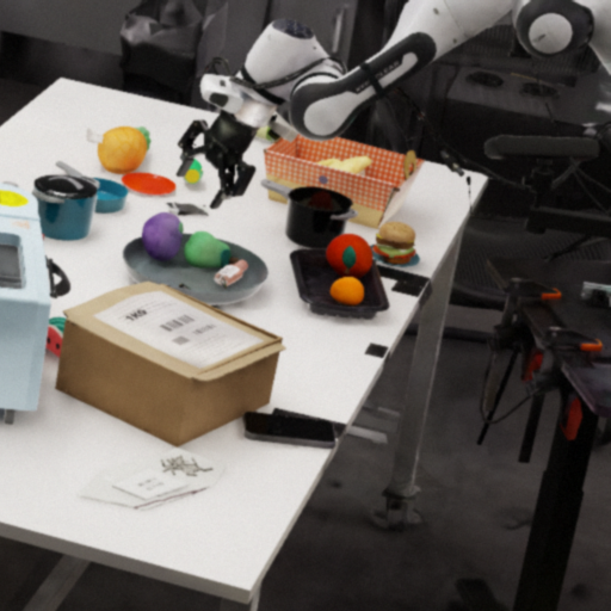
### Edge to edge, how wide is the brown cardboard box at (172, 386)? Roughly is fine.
1 ft

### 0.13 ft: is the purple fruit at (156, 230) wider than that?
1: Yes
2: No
1

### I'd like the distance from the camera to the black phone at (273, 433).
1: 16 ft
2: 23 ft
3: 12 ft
3

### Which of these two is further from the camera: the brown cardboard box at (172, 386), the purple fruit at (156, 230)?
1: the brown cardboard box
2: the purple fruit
2

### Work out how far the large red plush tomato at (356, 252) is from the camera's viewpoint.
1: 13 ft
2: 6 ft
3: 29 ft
1

